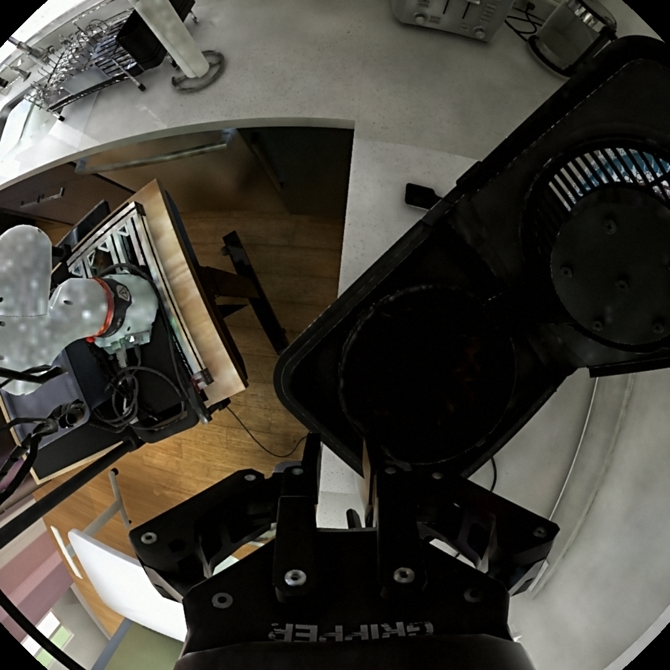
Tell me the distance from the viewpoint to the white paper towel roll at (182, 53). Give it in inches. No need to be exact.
Approximately 15 inches.
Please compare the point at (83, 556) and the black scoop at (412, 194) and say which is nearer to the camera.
The black scoop at (412, 194) is closest.
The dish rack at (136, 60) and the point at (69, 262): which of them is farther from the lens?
The point at (69, 262) is deeper.
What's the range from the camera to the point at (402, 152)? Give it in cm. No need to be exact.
I'd say 50 centimeters.
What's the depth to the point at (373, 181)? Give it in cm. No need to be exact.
Looks like 50 centimeters.
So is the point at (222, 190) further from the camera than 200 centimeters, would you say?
No
